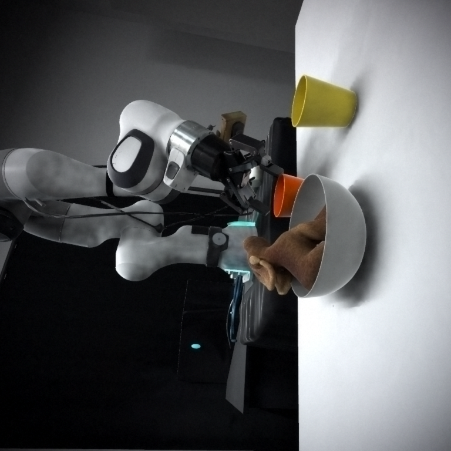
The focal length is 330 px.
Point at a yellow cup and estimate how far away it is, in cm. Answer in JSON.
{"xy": [322, 101], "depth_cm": 48.6}
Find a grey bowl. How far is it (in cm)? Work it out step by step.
Position in the image: (339, 199)
Endpoints: (325, 177), (329, 293)
Span in pixels = sqrt((329 - 325)^2 + (293 - 177)^2) = 116 px
Actual span ≈ 14.5 cm
Depth = focal length * actual span / span in pixels = 330 * 14.5 / 116 = 41.2 cm
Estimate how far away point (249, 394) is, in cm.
140.9
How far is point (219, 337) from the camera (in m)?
1.838
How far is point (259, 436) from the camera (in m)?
2.017
